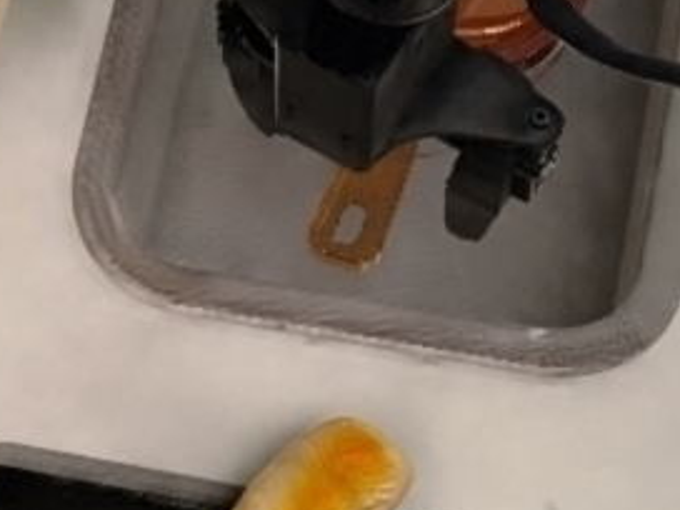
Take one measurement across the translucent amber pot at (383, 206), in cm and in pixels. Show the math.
Real size ~ 2.1 cm
Edge pixels: (330, 186), (394, 210)
Size in pixels = sqrt((394 - 330)**2 + (210 - 186)**2) = 68 px
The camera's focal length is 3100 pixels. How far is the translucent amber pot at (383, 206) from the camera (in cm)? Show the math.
Depth = focal length * real size / size in pixels = 3100 * 2.1 / 68 = 95.7 cm
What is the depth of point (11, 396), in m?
0.89
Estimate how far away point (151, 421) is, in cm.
88.1
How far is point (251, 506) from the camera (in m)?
0.84
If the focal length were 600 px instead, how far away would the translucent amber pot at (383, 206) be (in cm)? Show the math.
Depth = focal length * real size / size in pixels = 600 * 2.1 / 68 = 18.5 cm
